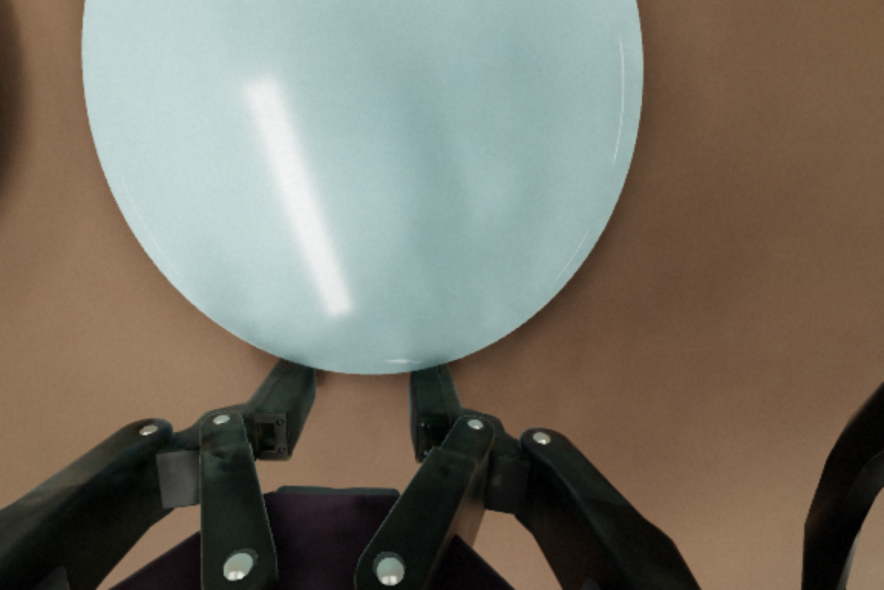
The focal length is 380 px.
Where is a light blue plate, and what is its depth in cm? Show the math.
Position in the image: (472, 52)
Edge pixels: (84, 92), (641, 92)
Size in pixels = 641 - 84 = 557 px
Physical size ≈ 16.0 cm
Distance = focal length · physical size / size in pixels = 380 · 16.0 / 557 = 10.9 cm
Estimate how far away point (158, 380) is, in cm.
18.0
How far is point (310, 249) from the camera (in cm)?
12.9
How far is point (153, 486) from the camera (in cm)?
10.6
